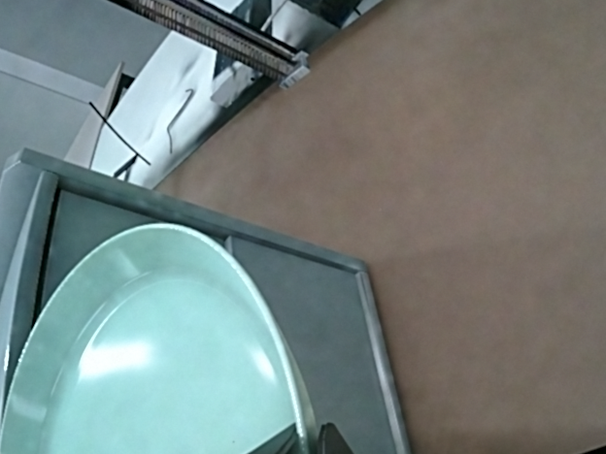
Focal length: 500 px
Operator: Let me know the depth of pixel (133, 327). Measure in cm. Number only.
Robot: 18.6
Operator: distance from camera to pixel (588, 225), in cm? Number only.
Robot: 33.2
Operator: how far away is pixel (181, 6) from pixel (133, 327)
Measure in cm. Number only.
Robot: 57.6
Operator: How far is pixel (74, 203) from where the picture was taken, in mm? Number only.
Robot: 348
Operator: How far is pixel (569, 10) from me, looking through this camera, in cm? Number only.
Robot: 39.1
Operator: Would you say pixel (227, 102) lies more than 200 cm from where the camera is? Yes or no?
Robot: No.
